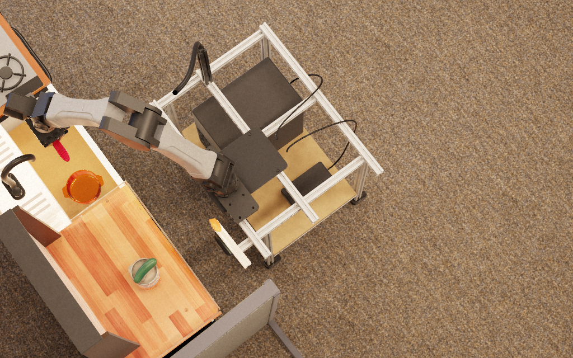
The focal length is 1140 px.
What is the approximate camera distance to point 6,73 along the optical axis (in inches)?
112.78

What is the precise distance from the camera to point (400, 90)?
11.202 ft

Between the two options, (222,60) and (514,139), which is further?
(514,139)

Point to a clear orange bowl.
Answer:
[85,187]

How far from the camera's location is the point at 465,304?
3255mm

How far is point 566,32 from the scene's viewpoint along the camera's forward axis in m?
3.456

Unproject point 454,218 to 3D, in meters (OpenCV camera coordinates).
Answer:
(0.486, 0.116, 3.316)

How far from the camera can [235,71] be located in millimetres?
3433

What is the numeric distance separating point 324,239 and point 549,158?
70.7cm

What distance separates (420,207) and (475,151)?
238 mm

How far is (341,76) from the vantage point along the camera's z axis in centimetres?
342.6

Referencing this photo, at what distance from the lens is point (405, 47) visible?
344.8 cm

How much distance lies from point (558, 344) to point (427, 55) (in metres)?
0.932

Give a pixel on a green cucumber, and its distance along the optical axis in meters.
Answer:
(148, 263), 2.649 meters

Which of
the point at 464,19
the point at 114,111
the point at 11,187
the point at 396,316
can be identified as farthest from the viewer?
the point at 464,19

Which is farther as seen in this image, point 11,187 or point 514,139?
point 514,139

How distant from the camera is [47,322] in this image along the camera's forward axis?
325.0 centimetres

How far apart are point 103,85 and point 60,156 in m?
0.643

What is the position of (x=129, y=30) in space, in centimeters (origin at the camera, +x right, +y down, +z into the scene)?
(-47.6, -45.0, 346.7)
